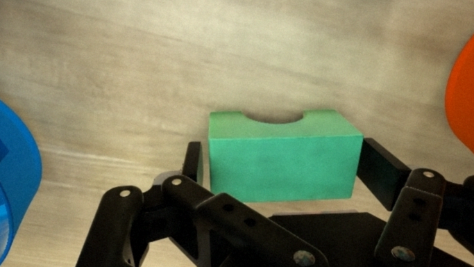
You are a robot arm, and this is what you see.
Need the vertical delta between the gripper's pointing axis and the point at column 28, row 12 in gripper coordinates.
up 7.2 cm

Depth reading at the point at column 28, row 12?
around 14.4 cm

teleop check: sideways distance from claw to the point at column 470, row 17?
right 10.3 cm

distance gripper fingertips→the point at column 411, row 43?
around 9.3 cm

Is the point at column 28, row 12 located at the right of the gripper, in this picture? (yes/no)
no

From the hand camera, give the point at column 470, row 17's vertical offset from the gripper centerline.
up 7.0 cm

